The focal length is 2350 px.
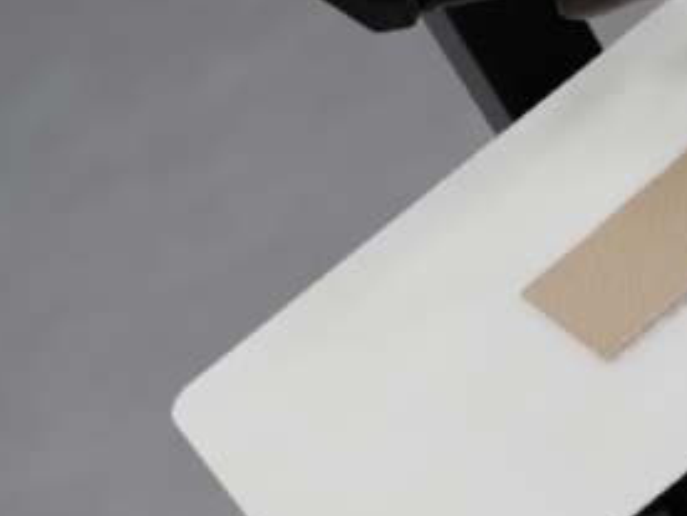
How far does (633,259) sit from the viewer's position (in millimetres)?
2266

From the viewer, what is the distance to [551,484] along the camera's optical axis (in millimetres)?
2113

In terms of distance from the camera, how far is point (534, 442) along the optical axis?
2165mm

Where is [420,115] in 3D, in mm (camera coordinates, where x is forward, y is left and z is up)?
(4116, -134, 248)

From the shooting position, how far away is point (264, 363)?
8.090 ft

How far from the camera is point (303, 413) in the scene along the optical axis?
2372mm

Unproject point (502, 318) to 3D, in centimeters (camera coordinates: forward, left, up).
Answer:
(231.8, -15.7, -6.0)

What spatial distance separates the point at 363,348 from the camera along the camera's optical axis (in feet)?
7.867

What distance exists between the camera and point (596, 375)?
2.188 metres

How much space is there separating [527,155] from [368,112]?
1.726 m

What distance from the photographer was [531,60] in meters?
2.986

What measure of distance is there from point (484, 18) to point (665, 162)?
62.2 cm
